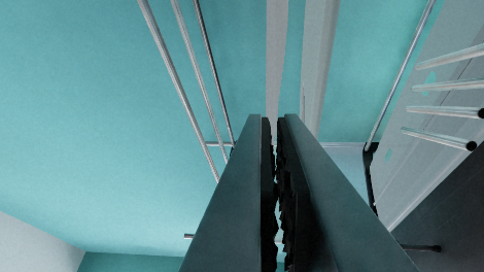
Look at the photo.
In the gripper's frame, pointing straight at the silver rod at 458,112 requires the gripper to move down.
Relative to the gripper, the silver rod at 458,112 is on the right.
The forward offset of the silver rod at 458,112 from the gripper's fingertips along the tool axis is 214 millimetres.
